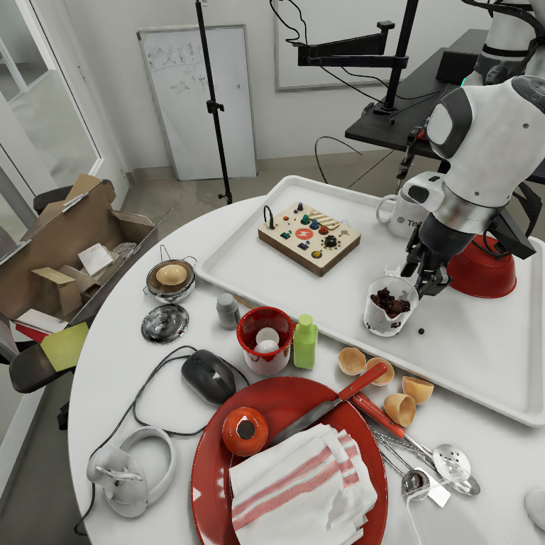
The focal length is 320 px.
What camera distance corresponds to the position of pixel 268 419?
1.576 ft

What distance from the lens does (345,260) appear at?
2.327 ft

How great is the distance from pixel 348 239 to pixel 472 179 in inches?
12.56

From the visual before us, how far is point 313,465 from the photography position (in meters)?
0.368

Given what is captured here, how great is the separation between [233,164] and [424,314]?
6.482 feet

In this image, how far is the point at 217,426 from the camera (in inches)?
18.19

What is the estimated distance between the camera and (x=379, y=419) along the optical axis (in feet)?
1.515

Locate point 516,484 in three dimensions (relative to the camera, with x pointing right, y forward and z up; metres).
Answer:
(0.325, 0.421, -0.282)

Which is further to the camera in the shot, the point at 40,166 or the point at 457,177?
the point at 40,166

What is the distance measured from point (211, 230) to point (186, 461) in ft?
1.690

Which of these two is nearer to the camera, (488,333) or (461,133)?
(461,133)

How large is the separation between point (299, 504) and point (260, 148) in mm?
2269

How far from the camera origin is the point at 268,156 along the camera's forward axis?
234.6 cm

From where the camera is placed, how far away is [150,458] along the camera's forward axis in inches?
17.94

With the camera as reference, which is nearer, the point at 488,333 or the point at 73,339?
the point at 488,333

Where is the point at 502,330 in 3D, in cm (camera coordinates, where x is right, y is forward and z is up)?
(41.8, 57.5, -10.5)

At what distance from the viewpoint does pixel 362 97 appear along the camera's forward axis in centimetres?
210.8
